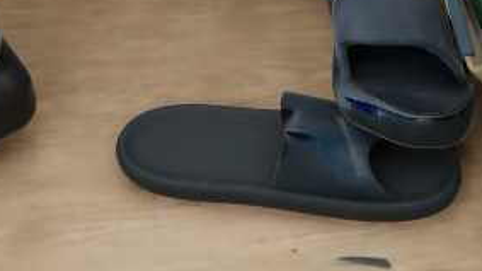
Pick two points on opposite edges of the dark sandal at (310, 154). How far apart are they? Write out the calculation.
Actual size ≈ 27.0 cm
Edge pixels: (121, 131), (461, 173)
Apparent size = √((461 − 121)² + (173 − 131)²) = 343 px
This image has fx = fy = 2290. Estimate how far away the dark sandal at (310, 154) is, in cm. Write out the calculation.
Depth = focal length × actual size / apparent size = 2290 × 27.0 / 343 = 180.3 cm
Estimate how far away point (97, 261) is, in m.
1.774
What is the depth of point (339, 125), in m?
1.747
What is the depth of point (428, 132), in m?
1.699
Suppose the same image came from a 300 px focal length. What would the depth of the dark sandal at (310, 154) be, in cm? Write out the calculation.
Depth = focal length × actual size / apparent size = 300 × 27.0 / 343 = 23.6 cm
